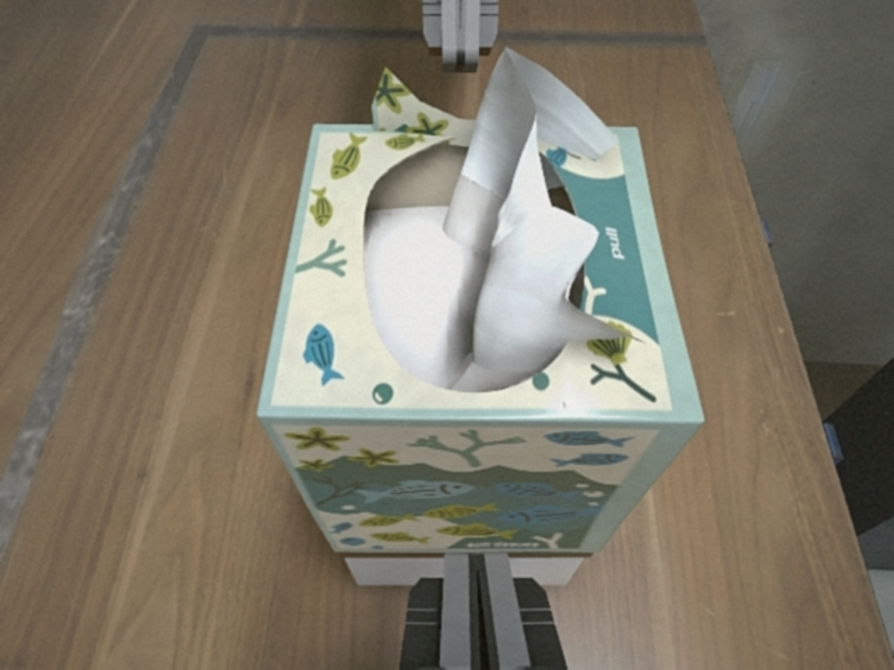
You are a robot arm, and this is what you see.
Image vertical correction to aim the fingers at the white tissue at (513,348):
Up.
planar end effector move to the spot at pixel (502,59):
9 mm to the right, then 122 mm up.
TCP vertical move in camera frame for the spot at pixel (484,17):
Up.
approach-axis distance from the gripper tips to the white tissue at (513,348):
40 mm.
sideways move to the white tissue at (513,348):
11 mm to the right.
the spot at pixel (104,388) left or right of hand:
Left.
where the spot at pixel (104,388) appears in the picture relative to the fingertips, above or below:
Above.
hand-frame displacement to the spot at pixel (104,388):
220 mm to the left, then 32 mm down, then 267 mm forward.
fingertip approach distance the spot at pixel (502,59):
70 mm.
